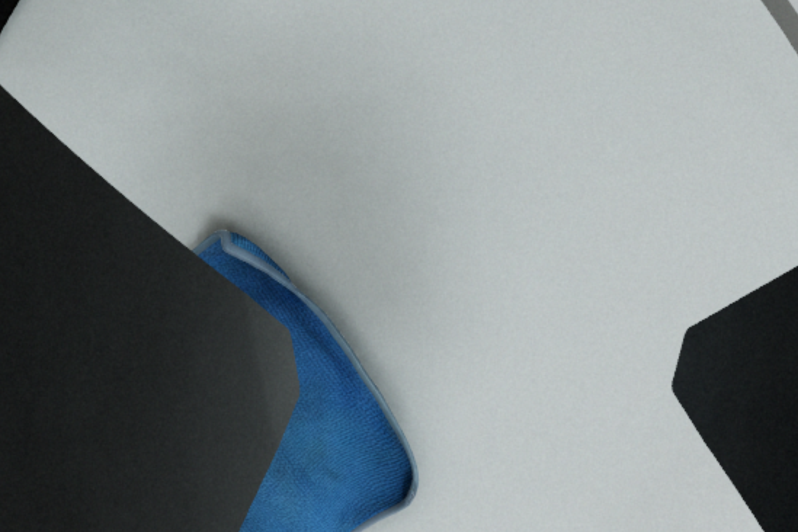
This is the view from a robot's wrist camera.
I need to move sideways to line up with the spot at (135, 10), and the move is 164 millimeters left.
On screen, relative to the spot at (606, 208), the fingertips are lower.
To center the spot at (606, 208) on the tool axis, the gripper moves 76 millimeters right and 18 millimeters down.
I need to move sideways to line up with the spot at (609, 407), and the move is 82 millimeters right.
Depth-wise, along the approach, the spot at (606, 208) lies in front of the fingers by 173 millimeters.
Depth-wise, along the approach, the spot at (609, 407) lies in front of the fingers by 138 millimeters.
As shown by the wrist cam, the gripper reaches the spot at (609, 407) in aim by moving down.
